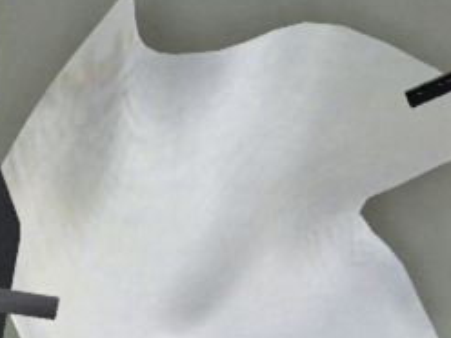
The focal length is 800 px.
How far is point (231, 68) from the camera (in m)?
0.124
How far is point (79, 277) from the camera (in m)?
0.124
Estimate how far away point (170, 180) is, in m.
0.122
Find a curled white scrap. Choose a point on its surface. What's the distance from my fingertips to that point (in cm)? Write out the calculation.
Where the fingertips would meet: pixel (317, 178), depth ≈ 11.7 cm
Curled white scrap: pixel (251, 228), depth ≈ 13.0 cm
Forward = object depth - fingertip depth = 13.0 - 11.7 = 1.3 cm
Right of the fingertips ≈ -1.1 cm
Down from the fingertips ≈ 0.9 cm
Total distance = √(forward² + right² + down²) = √(1.3² + (-1.1)² + 0.9²) = 1.9 cm
